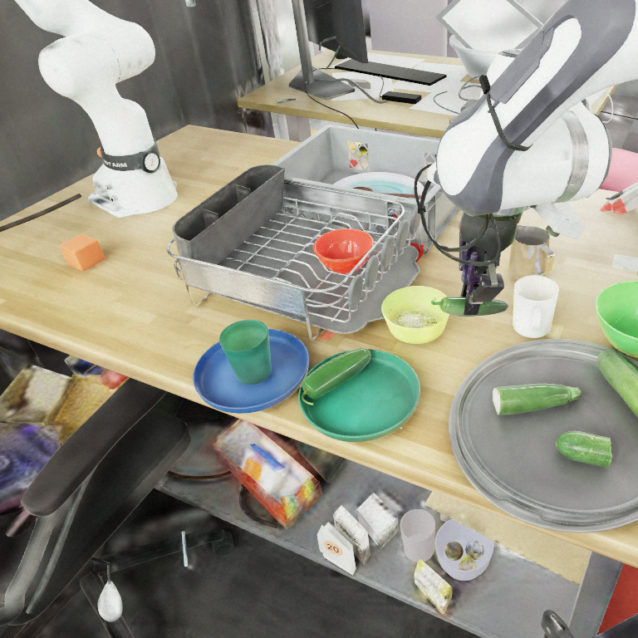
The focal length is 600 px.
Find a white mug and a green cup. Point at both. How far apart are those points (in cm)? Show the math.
White mug: pixel (537, 316), depth: about 95.1 cm
Green cup: pixel (253, 362), depth: about 92.3 cm
Difference across the image: about 44.9 cm
Depth difference = 95.1 - 92.3 = 2.8 cm
Total distance = sqrt(difference across the image^2 + depth difference^2) = sqrt(44.9^2 + 2.8^2) = 45.0 cm
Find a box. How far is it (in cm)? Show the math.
Position in the image: (295, 492)
Edges: (247, 489), (285, 452)
Span in pixels = sqrt((285 - 247)^2 + (489 - 452)^2) = 53 px
Physical span: about 12.8 cm
Distance = focal length * physical span / span in pixels = 600 * 12.8 / 53 = 144.9 cm
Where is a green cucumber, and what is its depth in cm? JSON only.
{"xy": [448, 305], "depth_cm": 84.3}
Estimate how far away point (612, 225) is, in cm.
129.1
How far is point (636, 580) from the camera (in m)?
1.454
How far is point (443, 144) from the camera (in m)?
0.587
